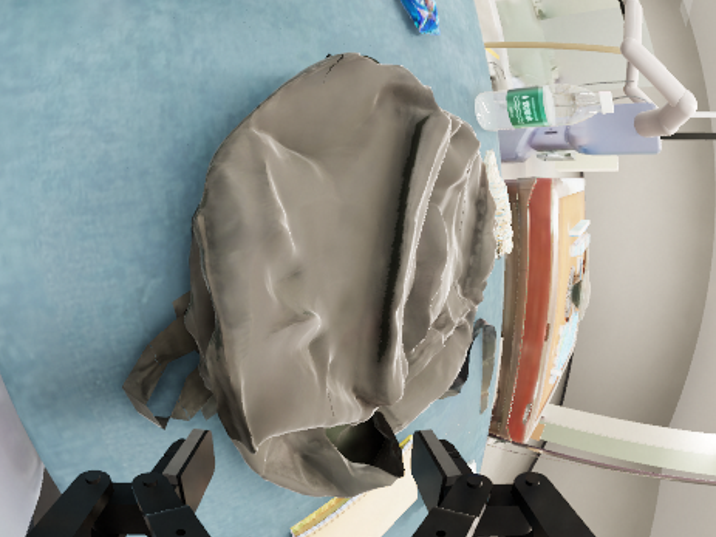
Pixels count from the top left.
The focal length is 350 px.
[request] Out of pixel column 269, row 308 and the clear water bottle at column 508, row 106, which is closer in?
[reply] Pixel column 269, row 308.
[request] Which would the camera see as farther away: the backpack at column 381, row 222 or pixel column 340, row 107?
[reply] The backpack at column 381, row 222.
[request] How much further from the lens than pixel column 364, row 183 is pixel column 358, row 502? Report lengths in centimeters.
[reply] 11.6 cm.
[request] Work out how far pixel column 184, row 418 is from the camera's viewpoint. Report lengths in centimeters.
[reply] 20.9 cm.
[request] Taking depth into account, what's the distance between the clear water bottle at column 508, row 106 and the backpack at column 381, row 222? Report lengths in centimeters.
[reply] 35.6 cm.
